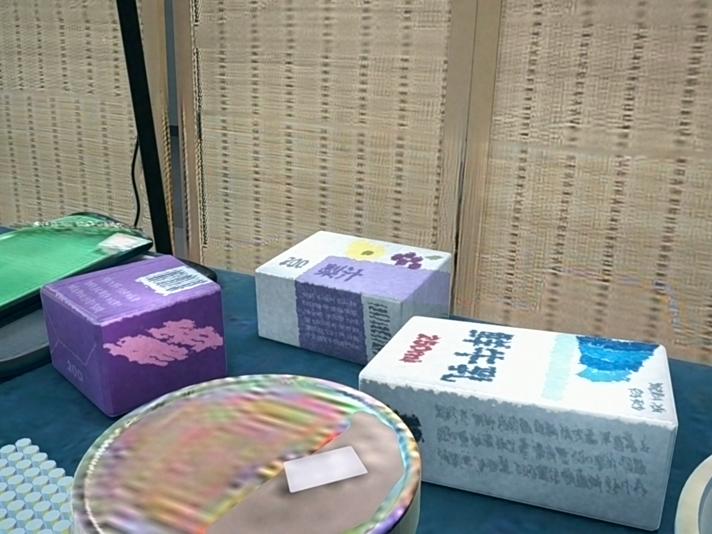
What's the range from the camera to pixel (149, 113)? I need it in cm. Approximately 94.9 centimeters.
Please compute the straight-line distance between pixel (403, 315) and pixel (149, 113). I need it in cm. 71.9 centimeters
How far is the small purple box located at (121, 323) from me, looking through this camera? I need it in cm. Somewhere near 29.9 centimeters.
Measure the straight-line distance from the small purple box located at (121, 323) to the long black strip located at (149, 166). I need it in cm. Looks like 72.4 centimeters.
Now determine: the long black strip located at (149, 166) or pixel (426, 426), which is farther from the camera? The long black strip located at (149, 166), I'd say.
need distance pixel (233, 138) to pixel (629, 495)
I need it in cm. About 97.5 centimeters apart.
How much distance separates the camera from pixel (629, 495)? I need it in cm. About 24.1 centimeters from the camera.
